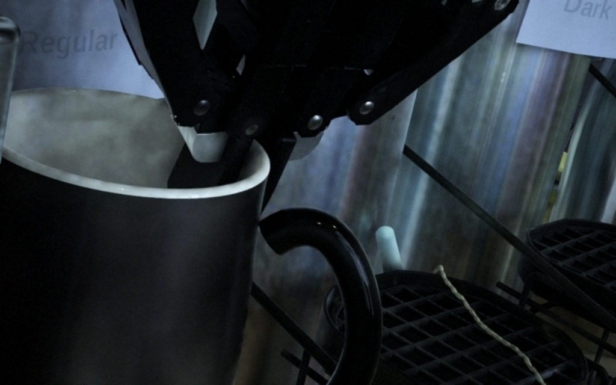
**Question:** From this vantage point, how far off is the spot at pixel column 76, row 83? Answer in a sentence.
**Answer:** It's roughly 15.6 inches from the lens.

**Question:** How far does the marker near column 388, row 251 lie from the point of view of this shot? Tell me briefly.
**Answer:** About 21.5 inches.

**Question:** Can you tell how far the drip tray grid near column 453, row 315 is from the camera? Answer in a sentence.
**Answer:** That's 20.6 inches.

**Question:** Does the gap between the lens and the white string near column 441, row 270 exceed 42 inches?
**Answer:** No

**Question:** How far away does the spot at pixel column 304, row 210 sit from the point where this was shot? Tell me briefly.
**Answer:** 12.8 inches.

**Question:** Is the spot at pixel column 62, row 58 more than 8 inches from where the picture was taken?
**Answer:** Yes

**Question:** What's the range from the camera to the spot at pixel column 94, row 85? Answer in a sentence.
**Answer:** The camera is 15.9 inches from the spot at pixel column 94, row 85.

